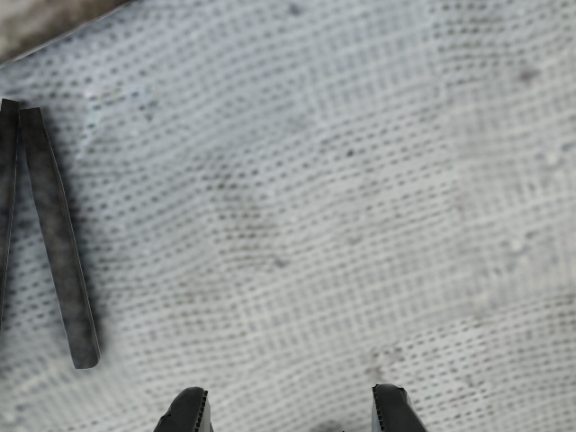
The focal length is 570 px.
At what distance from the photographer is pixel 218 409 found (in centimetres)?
22.9

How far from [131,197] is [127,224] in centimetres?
1.0

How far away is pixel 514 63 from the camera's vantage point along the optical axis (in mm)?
197

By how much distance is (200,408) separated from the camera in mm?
90

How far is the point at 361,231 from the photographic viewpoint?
0.211 meters

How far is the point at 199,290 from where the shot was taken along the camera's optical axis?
21.4 centimetres

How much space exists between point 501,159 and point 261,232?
0.297 ft

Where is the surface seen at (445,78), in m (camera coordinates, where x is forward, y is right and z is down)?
(0.197, 0.054, -0.047)

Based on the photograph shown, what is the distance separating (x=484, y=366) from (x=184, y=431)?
0.584ft

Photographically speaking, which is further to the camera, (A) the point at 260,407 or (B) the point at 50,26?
(A) the point at 260,407

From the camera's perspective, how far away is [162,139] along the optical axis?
0.197 meters

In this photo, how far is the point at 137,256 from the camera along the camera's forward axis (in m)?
0.208

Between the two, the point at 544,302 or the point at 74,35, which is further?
the point at 544,302

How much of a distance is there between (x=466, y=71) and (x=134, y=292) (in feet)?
0.466

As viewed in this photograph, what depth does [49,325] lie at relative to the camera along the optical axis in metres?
0.214

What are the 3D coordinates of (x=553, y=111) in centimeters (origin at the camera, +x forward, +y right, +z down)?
(20.3, 9.4, -3.7)

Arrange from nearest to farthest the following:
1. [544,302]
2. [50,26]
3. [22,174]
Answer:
[50,26] < [22,174] < [544,302]

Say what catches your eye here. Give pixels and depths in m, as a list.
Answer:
- thin dark bar (81, 327): 0.204 m
